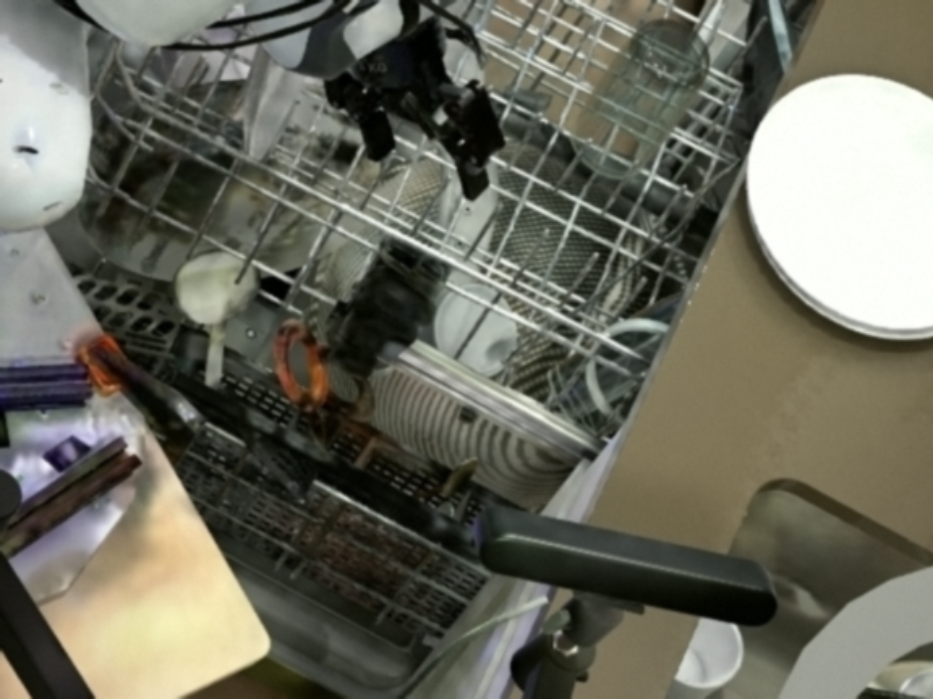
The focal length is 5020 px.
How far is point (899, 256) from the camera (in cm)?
353.8
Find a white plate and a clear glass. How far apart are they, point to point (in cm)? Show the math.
White plate: pixel (836, 148), depth ≈ 355.9 cm
Clear glass: pixel (668, 80), depth ≈ 376.6 cm
Offset in the image plane ≈ 13.2 cm
Depth offset = 376.6 - 355.9 = 20.7 cm
Straight-line distance = √(offset in the image plane² + depth offset²) = √(13.2² + 20.7²) = 24.6 cm
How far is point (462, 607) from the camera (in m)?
3.992
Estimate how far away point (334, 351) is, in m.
3.742
